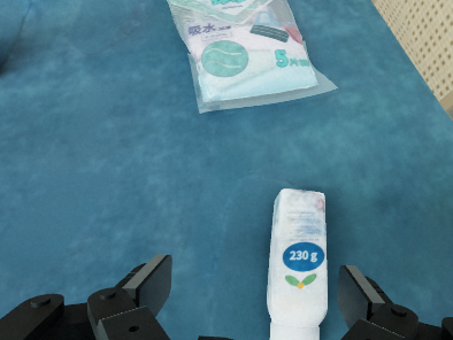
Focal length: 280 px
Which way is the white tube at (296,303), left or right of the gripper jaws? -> Compared with the jaws, the white tube at (296,303) is off to the right.
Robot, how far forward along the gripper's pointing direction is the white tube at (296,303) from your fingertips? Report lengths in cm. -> Measured along the approach axis, the fingertips are short of the white tube at (296,303) by 6.9 cm.
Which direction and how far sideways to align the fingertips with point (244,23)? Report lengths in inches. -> The left/right displacement of point (244,23) relative to the tool tip is 0.8 in left.
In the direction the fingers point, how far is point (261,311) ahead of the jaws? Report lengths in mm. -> The forward distance from the fingertips along the gripper's pointing direction to point (261,311) is 102 mm.
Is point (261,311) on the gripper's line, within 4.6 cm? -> No
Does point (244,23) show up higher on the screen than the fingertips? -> Yes.
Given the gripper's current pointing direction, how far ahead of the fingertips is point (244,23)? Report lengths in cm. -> Only counting the approach direction, point (244,23) is forward of the fingertip plane by 24.4 cm.
